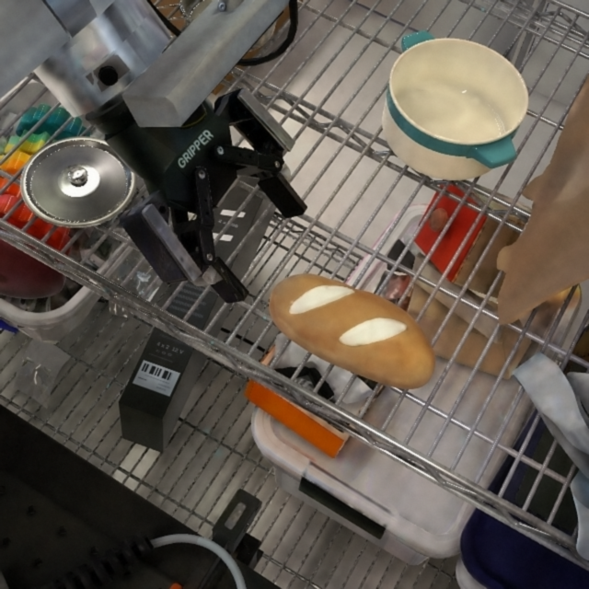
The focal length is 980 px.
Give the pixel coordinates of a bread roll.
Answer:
[346,339]

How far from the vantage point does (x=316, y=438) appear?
1.17 meters

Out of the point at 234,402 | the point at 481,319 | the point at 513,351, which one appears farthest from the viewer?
the point at 234,402

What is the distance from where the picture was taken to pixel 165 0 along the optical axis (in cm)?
176.7

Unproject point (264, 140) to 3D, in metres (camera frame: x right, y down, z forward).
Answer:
(-0.023, -0.118, 0.754)

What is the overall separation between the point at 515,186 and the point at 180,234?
4.055 ft

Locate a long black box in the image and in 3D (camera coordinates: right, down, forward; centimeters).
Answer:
(143,424), at (-19.8, 17.0, 128.9)

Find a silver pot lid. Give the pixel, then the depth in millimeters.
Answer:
[75,165], 856 millimeters

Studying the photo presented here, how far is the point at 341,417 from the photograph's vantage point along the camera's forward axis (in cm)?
75.7

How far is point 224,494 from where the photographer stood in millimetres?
1460

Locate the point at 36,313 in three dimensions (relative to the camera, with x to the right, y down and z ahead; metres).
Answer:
(-0.339, 0.025, 1.294)

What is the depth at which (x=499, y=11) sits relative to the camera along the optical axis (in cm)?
186.1

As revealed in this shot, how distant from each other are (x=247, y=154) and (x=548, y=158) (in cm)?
127.0

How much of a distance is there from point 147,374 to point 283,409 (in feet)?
0.71

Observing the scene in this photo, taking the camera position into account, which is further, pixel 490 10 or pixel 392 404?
pixel 392 404

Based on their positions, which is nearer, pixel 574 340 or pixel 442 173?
pixel 574 340

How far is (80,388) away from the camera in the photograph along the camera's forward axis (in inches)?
60.22

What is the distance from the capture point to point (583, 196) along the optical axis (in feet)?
2.77

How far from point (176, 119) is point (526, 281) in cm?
36.1

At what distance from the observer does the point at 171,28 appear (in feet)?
2.53
